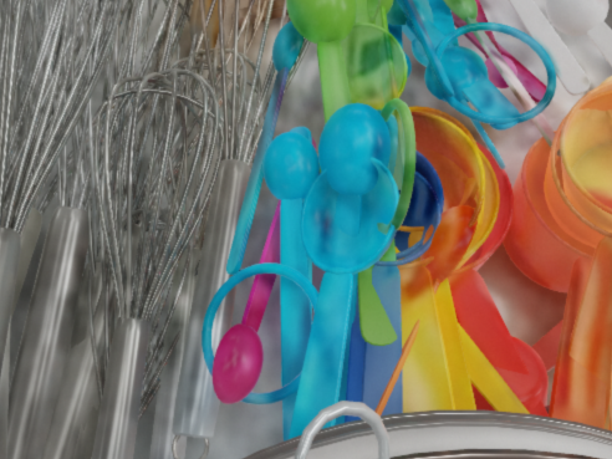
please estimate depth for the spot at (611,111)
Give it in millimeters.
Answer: Approximately 297 millimeters.
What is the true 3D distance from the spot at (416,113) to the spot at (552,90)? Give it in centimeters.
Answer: Around 6.5 centimeters.
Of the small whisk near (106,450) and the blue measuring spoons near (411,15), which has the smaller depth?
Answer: That's the small whisk.
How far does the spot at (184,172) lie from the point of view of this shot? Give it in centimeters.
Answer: Its depth is about 31.5 centimeters.
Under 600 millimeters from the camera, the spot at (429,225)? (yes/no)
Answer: Yes
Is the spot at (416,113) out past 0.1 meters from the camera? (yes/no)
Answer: Yes
